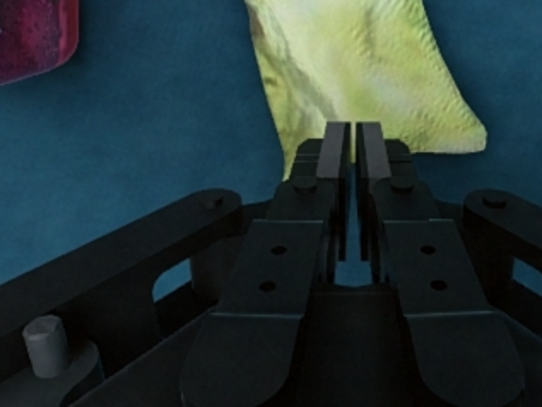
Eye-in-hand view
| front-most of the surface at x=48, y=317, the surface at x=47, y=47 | surface at x=48, y=317 |
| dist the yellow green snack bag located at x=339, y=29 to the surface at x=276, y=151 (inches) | 2.9 |
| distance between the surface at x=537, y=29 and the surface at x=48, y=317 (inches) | 8.6 |
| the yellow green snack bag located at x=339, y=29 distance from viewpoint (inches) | 8.2 |
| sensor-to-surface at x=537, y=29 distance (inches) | 9.0 |
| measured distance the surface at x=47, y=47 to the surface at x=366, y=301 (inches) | 7.3 |
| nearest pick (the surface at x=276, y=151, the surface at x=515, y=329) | surface at x=515, y=329 |
